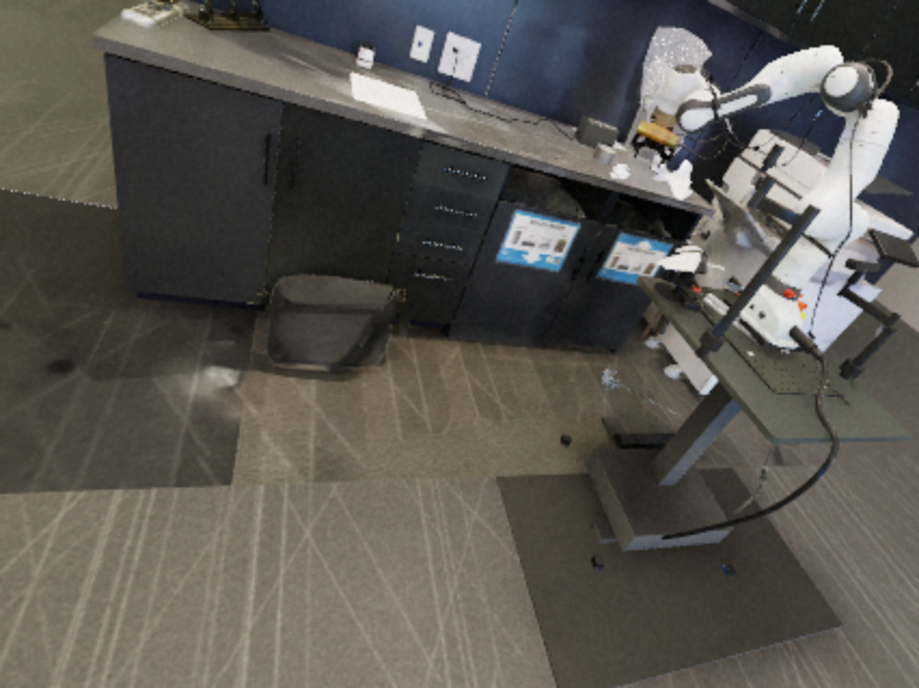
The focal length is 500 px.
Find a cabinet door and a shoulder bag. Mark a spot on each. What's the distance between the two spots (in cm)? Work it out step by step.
Cabinet door: at (339, 199), depth ~ 162.9 cm
Shoulder bag: at (313, 309), depth ~ 173.8 cm
Offset across the image ~ 37.6 cm
Depth offset = 173.8 - 162.9 = 10.9 cm
Distance = sqrt(offset across the image**2 + depth offset**2) = sqrt(37.6**2 + 10.9**2) = 39.1 cm
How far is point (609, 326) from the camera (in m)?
2.401
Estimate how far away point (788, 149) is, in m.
2.183
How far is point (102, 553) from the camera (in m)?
1.131
